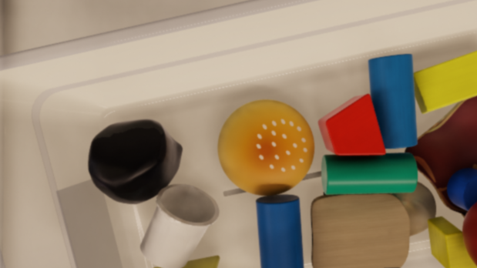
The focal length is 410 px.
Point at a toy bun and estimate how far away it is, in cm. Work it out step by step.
Pixel: (280, 155)
Edges: (217, 147), (314, 147)
Size in the image = 314 - 217 = 97 px
Real size ≈ 6.8 cm
Depth = focal length * real size / size in the image = 410 * 6.8 / 97 = 28.7 cm
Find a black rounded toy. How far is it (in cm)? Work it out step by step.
Pixel: (119, 172)
Edges: (99, 190), (165, 129)
Size in the image = sqrt((165 - 99)^2 + (190 - 129)^2) = 90 px
Real size ≈ 5.6 cm
Depth = focal length * real size / size in the image = 410 * 5.6 / 90 = 25.5 cm
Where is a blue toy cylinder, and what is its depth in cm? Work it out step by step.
Pixel: (290, 266)
Edges: (258, 244), (301, 241)
Size in the image = sqrt((301 - 258)^2 + (244 - 241)^2) = 43 px
Real size ≈ 3.0 cm
Depth = focal length * real size / size in the image = 410 * 3.0 / 43 = 28.6 cm
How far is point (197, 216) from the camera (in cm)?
29.8
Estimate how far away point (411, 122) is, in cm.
26.9
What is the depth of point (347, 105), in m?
0.264
